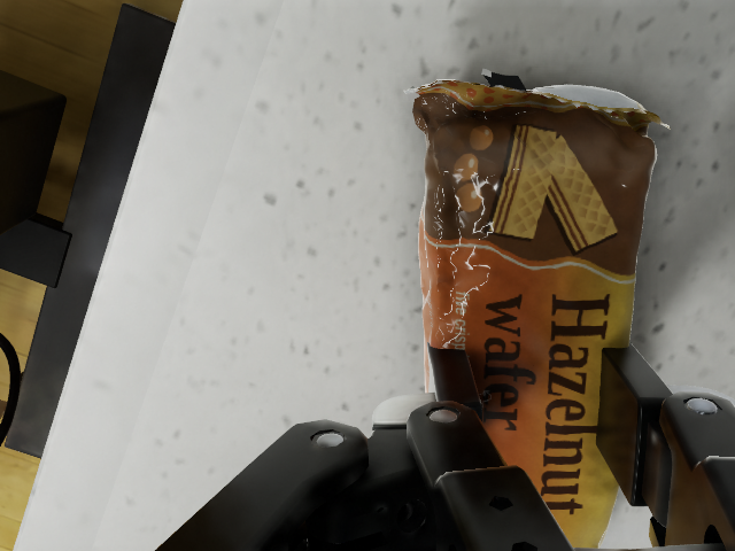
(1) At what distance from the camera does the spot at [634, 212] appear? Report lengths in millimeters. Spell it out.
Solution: one hundred forty-four millimetres
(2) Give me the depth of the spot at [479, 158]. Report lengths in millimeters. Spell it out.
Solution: one hundred forty-four millimetres
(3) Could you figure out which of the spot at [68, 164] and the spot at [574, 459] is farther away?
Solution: the spot at [68, 164]
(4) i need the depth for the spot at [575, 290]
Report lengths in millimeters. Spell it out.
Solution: one hundred forty-eight millimetres
